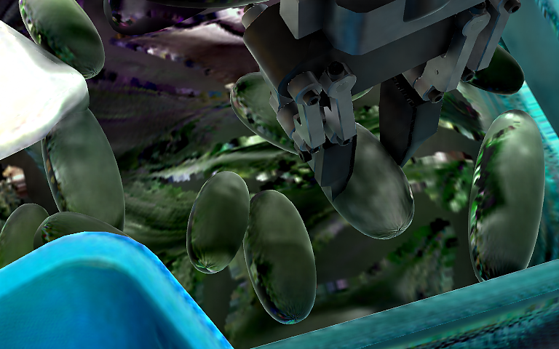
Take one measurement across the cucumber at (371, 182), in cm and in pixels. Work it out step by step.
Real size ≈ 2.9 cm
Opposite edges: (337, 211), (396, 163)
Size in pixels = √((396 − 337)² + (211 − 163)²) = 76 px
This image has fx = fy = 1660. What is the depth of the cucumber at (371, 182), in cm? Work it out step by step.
Distance = focal length × real size / size in pixels = 1660 × 2.9 / 76 = 63.3 cm
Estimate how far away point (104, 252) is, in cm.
56.6
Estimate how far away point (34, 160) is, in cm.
77.3
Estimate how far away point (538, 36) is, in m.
0.78
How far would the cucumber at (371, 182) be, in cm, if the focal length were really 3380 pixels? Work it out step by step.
Distance = focal length × real size / size in pixels = 3380 × 2.9 / 76 = 129.0 cm
